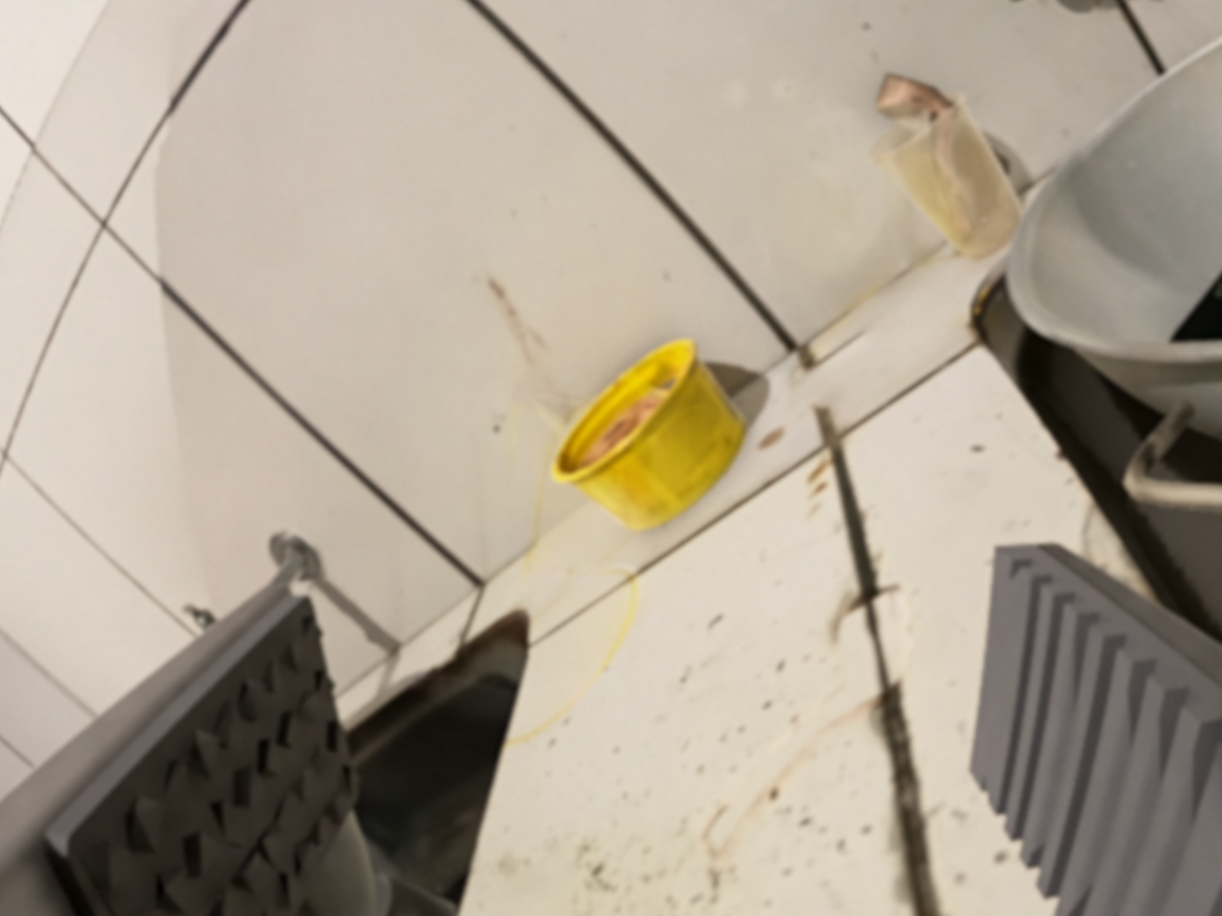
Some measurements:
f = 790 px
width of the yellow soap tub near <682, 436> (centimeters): 10.1
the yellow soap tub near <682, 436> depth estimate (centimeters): 44.1
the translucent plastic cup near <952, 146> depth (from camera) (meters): 0.371
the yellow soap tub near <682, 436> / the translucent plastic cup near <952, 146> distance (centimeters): 22.4
